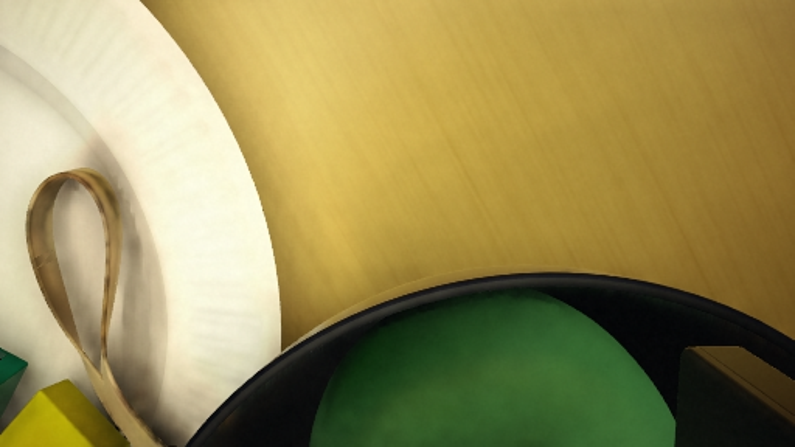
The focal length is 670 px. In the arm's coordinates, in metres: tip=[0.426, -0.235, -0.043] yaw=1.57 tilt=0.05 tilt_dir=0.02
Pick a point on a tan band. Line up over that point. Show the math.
Tan band: at (38, 259)
Going straight down, the gripper lands at: (354, 326)
Gap right in the image ≈ -0.087 m
Gap up in the image ≈ -0.001 m
Image right, in the arm's axes = (cos(yaw), sin(yaw)) = (cos(1.57), sin(1.57)) = (0.001, 1.000)
Image up, in the arm's axes = (-sin(yaw), cos(yaw)) = (-1.000, 0.001)
Move = gap right · image right + gap up · image up = -0.087 · (0.001, 1.000) + (-0.001) · (-1.000, 0.001) = (0.001, -0.087) m
Target = tip + move = (0.426, -0.235) + (0.001, -0.087) = (0.427, -0.322) m
Distance to move = √(0.001² + (-0.087)²) = 0.087 m
Already lined up (within 0.02 m)? 0.087 ≥ 0.02, so no
